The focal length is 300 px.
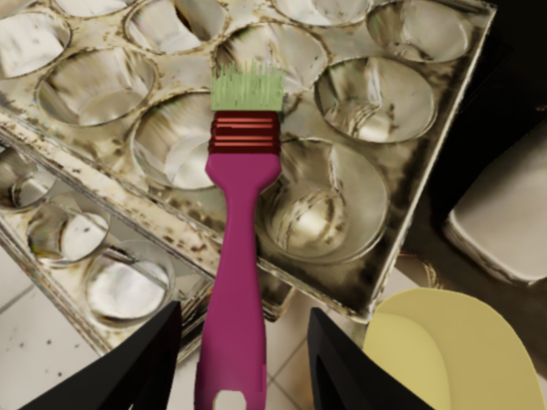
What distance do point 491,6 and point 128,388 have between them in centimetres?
32.1

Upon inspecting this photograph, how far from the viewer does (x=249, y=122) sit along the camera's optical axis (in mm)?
166

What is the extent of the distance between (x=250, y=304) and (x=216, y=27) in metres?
0.231

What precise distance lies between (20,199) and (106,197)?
0.631ft

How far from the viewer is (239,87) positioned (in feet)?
0.596

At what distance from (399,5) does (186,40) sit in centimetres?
17.6

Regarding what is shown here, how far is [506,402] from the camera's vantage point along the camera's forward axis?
9.86 inches

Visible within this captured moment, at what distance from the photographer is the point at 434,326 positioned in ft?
1.057

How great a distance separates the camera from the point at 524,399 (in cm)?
23.6

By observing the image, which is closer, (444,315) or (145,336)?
(145,336)

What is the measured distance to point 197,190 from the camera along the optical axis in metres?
0.158

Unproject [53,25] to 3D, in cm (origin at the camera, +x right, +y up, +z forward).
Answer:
(-17.8, 14.5, 22.8)

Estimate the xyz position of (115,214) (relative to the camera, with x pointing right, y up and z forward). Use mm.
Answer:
(-119, -7, 216)

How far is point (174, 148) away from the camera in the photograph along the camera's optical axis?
204 mm

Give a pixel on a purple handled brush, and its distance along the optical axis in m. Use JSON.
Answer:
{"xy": [249, 162], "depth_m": 0.150}

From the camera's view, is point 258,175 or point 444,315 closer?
point 258,175

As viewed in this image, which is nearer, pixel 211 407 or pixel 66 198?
pixel 211 407

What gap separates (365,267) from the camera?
0.145 m
